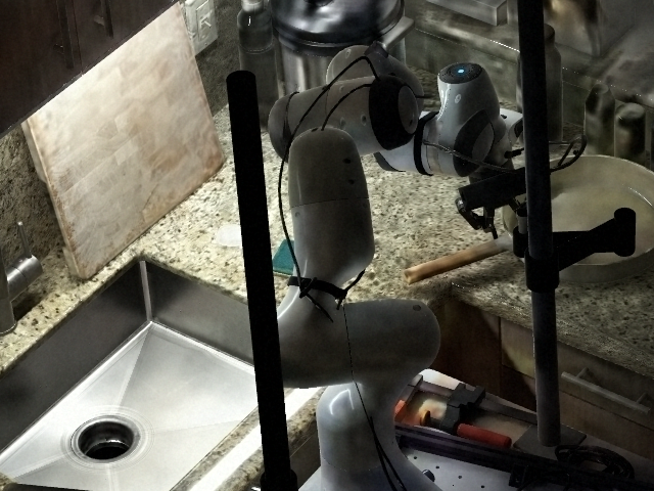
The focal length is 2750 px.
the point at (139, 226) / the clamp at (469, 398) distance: 2.2ft
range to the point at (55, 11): 12.6ft
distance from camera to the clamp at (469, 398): 13.9ft
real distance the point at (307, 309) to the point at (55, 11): 1.8ft
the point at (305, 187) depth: 12.4ft
